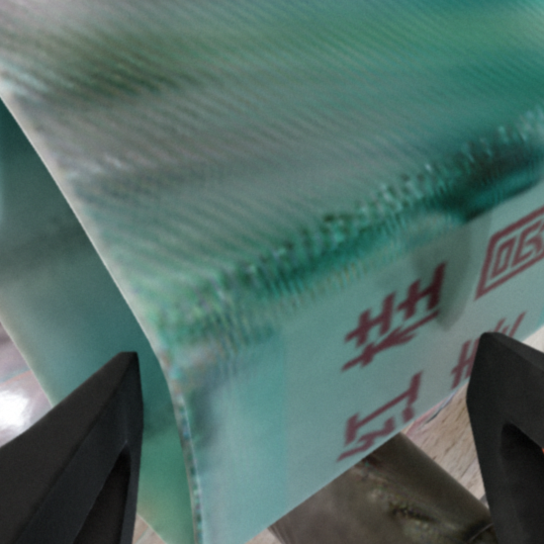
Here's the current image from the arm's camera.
the teal hexagonal tub near 400,84 distance from lens (metres):
0.098
measured distance the teal hexagonal tub near 400,84 to the spot at pixel 504,189 (metres):
0.021
range to the spot at pixel 461,391 (metres):
0.477
